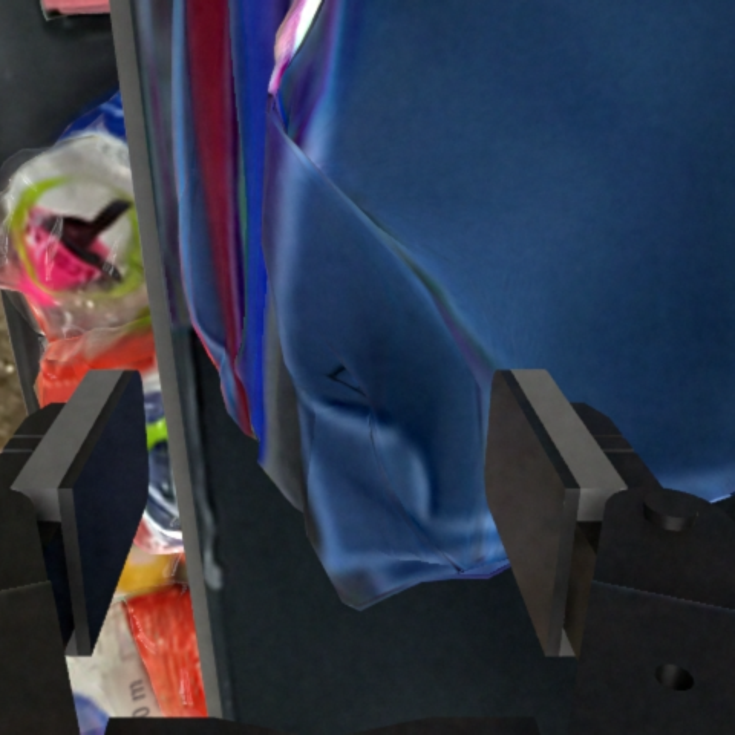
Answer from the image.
How much space is there between your fingertips and the surface at (141, 127) (cm)?
21.5
am I lined up on the surface at (622, 68) to within 4 centimetres
True or false?
False
How far do I shift left or right to line up with the surface at (504, 164) (cm)? Positive means left.
-4.0
The surface at (504, 164): how far above or below the gripper axis, as the wrist camera sees it (cm)? Use signs: + is down.
-2.8
Give the depth of the surface at (504, 164) relative to the camera. [cm]
18.5
